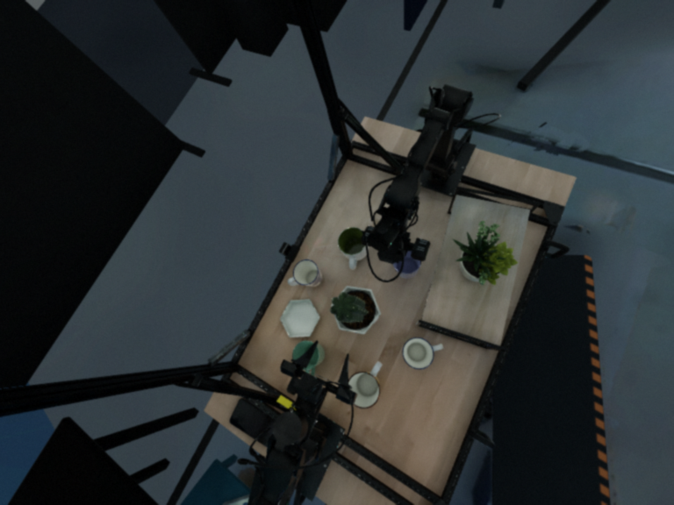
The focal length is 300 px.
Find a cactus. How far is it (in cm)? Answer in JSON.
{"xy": [348, 316], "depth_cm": 72.6}
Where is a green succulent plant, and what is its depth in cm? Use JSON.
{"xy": [492, 260], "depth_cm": 71.4}
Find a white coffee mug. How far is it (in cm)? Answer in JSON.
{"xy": [422, 352], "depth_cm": 93.2}
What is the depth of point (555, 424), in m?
1.409
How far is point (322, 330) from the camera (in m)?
1.021
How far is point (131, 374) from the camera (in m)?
0.653
